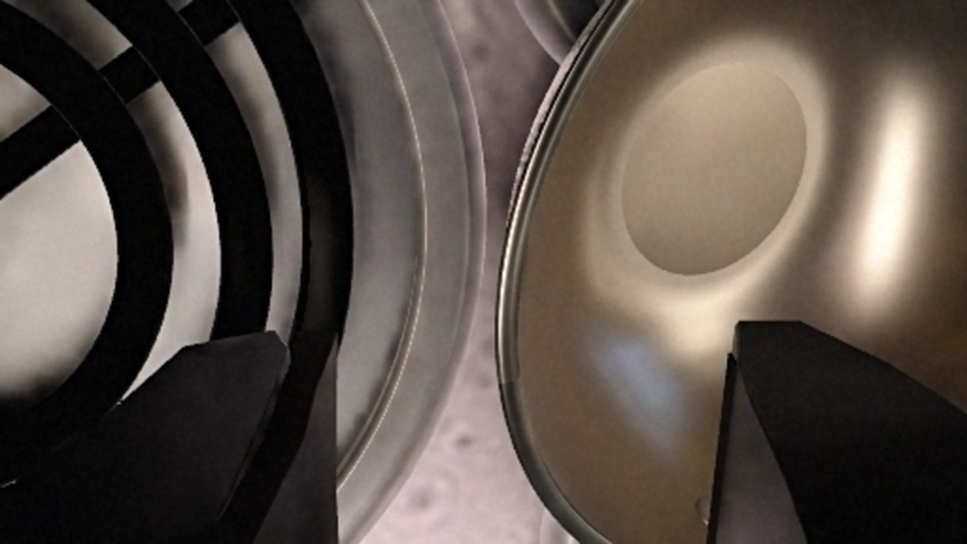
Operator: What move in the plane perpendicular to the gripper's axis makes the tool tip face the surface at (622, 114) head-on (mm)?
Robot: right 15mm, up 13mm
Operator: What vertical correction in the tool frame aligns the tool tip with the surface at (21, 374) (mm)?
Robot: down 15mm
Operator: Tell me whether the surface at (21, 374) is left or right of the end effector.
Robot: left
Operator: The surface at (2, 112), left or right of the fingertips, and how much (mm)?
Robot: left 61mm
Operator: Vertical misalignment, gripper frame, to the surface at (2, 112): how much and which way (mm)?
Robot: up 16mm
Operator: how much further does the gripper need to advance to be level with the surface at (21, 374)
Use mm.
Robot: 35mm
